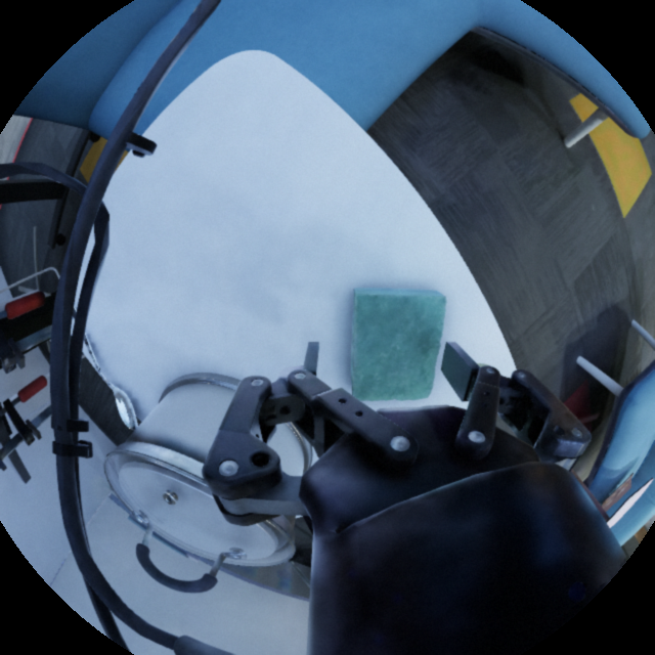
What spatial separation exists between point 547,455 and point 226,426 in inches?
4.68

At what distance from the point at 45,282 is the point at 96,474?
1.175m

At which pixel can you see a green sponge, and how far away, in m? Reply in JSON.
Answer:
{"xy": [393, 339], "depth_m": 0.170}

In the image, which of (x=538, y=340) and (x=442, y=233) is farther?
(x=538, y=340)

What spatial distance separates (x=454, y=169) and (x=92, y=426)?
2.315m

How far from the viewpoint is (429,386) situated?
0.592ft

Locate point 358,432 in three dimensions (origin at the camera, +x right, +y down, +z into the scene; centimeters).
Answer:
(0.9, 3.2, 7.5)

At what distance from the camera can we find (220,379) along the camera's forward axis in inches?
8.04

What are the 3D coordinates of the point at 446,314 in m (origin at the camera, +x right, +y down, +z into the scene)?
(0.088, -0.009, 0.180)

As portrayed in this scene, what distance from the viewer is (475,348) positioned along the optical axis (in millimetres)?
188

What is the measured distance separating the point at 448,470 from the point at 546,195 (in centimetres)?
108.2

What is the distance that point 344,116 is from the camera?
13.5cm

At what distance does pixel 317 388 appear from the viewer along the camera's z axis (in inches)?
4.05

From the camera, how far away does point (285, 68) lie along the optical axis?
0.121 meters

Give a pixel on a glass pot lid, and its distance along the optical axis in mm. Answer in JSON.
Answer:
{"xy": [175, 484], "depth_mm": 116}

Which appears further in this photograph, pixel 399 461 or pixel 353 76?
pixel 353 76

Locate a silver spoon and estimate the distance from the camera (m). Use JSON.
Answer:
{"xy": [131, 418], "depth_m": 0.229}

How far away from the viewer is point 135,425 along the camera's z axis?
225 mm

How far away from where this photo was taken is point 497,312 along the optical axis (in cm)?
79.8

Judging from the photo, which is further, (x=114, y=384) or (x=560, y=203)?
(x=560, y=203)
